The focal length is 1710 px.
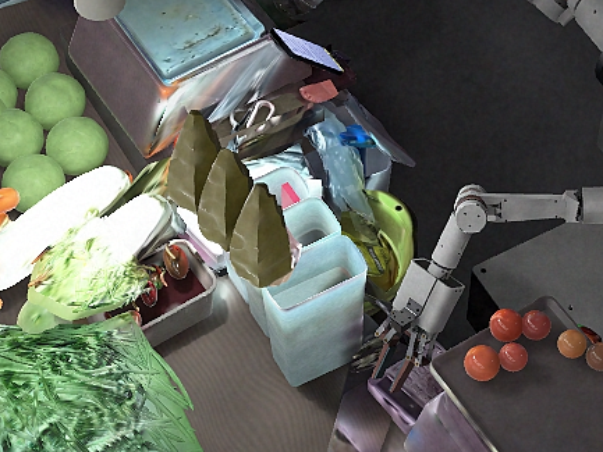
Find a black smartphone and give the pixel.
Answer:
(300, 53)

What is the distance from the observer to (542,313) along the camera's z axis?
249.4cm

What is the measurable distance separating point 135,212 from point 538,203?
0.69 m

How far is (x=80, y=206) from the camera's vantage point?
2813 mm

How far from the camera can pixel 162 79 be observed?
2790 millimetres

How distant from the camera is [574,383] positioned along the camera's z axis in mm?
2468

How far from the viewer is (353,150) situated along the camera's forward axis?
3.00 metres

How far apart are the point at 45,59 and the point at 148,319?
568 millimetres

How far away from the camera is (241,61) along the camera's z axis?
284.9 cm

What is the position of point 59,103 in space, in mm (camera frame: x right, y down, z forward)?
(-426, -215, 3013)

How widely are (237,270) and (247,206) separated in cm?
13.2

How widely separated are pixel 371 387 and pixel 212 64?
58.8 cm

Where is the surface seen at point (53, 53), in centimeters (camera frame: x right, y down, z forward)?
(-44.7, -31.2, 309.8)

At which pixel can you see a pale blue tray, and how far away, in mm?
[177,41], 2842 mm

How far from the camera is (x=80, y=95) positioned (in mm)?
3041

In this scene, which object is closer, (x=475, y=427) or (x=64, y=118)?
(x=475, y=427)

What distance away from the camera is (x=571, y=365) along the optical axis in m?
2.48

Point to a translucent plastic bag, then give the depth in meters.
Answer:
[336, 153], 2.983 meters

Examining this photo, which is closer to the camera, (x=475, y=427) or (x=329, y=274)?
(x=475, y=427)

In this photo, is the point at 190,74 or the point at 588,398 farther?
the point at 190,74
